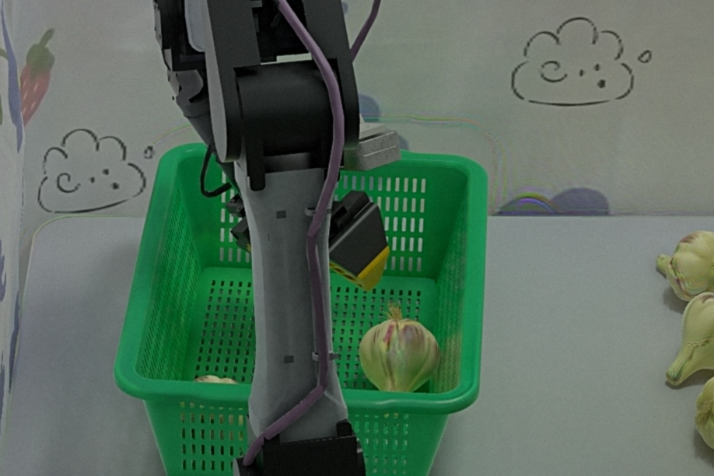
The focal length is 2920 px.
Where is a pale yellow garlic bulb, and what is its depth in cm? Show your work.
Location: (410, 344)
Edge pixels: (368, 331), (428, 379)
Apparent span = √((428 - 368)² + (379 - 331)²) = 77 px
True span ≈ 6.0 cm
Distance from the camera = focal length × true span / apparent span = 2920 × 6.0 / 77 = 227.5 cm
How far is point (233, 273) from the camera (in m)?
2.446
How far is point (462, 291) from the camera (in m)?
2.265
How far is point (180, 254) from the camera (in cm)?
237.2
